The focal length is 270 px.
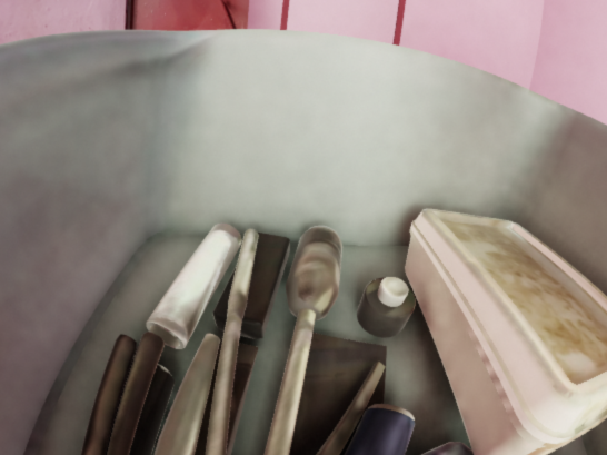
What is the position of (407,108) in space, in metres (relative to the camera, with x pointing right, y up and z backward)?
(0.041, 0.047, -0.096)

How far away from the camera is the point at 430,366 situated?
0.257 feet

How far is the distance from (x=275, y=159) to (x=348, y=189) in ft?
0.111

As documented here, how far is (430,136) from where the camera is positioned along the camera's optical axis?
0.336 ft

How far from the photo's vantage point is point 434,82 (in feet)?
0.294

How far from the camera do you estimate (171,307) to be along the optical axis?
7.5 centimetres

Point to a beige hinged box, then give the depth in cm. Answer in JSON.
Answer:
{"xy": [523, 362], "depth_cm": 3.5}

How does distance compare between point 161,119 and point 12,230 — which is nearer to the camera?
point 12,230

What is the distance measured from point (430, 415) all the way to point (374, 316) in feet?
0.128

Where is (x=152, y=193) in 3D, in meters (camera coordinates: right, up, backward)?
(-0.065, 0.014, -0.104)

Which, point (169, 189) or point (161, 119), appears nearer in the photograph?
point (161, 119)

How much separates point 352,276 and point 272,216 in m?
0.044

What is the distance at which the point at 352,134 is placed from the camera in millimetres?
103

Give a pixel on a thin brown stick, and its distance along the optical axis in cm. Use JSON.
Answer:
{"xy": [361, 397], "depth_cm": 6.3}

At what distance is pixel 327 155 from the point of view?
107mm

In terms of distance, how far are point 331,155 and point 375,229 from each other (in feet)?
0.142

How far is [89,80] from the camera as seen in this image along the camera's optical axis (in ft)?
0.143

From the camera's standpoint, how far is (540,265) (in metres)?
0.070

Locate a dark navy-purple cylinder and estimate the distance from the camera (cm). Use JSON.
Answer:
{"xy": [384, 445], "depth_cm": 4.6}

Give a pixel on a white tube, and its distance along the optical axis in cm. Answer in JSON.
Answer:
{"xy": [182, 308], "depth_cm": 7.7}

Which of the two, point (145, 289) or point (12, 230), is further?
point (145, 289)
